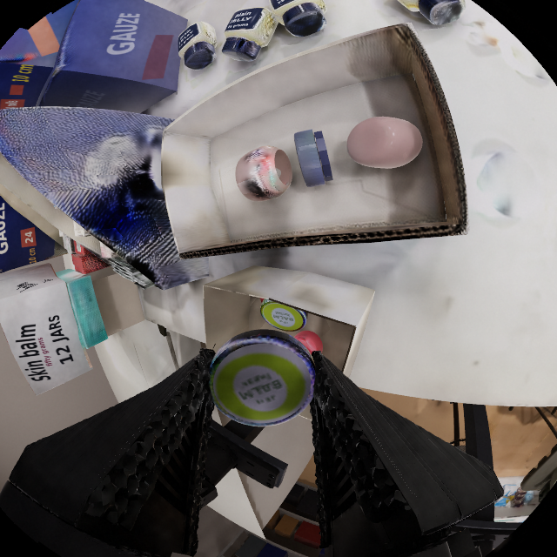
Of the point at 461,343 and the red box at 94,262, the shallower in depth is the point at 461,343.
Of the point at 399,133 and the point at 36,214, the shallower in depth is the point at 399,133.
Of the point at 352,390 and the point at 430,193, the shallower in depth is the point at 352,390.
